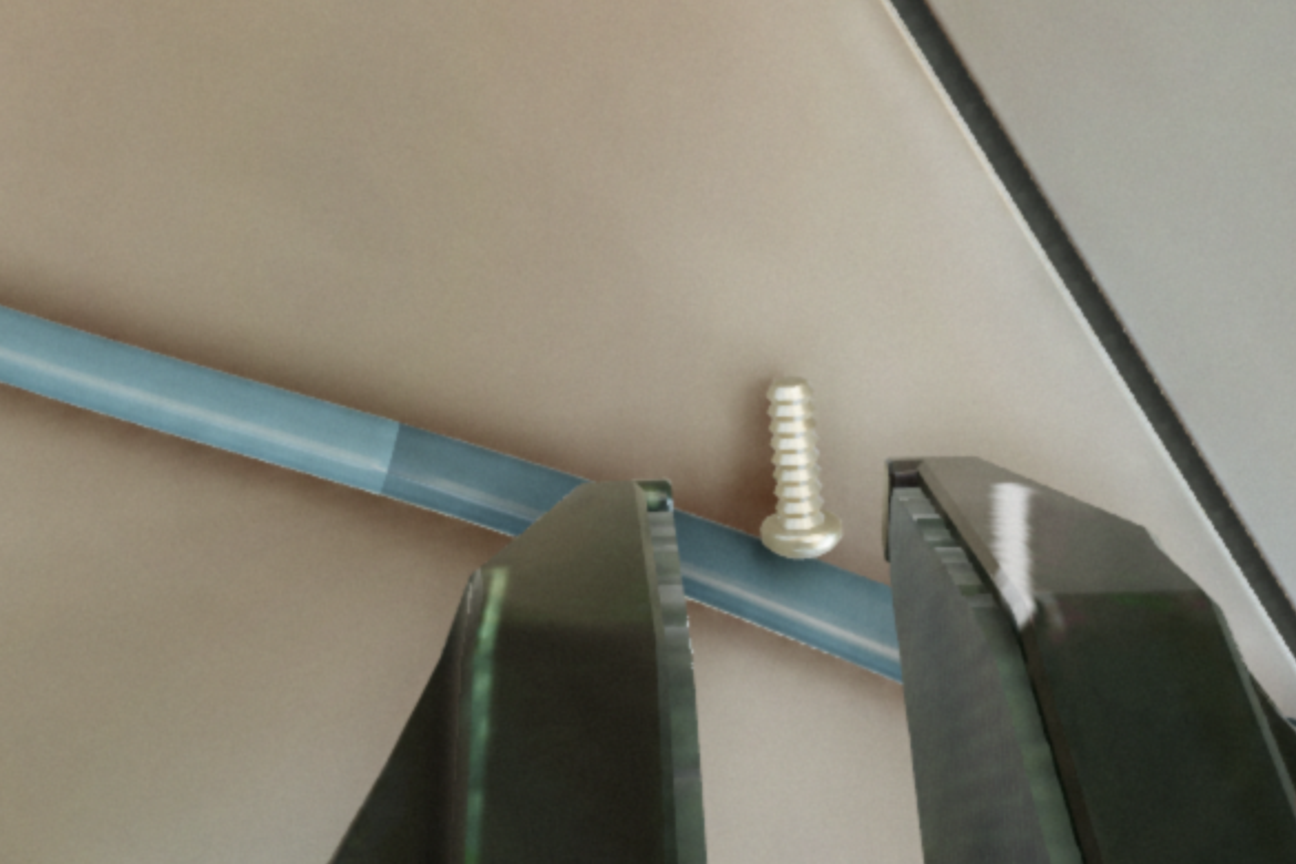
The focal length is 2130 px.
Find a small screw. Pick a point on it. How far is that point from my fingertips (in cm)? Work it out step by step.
Where the fingertips would meet: at (786, 526), depth ≈ 11.0 cm
Small screw: at (796, 406), depth ≈ 11.6 cm
Forward = object depth - fingertip depth = 11.6 - 11.0 = 0.6 cm
Right of the fingertips ≈ 0.1 cm
Down from the fingertips ≈ -0.6 cm
Straight-line distance = sqrt(forward^2 + right^2 + down^2) = sqrt(0.6^2 + 0.1^2 + (-0.6)^2) = 0.9 cm
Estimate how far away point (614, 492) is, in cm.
10.4
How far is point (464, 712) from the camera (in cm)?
7.5
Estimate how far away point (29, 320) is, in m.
0.115
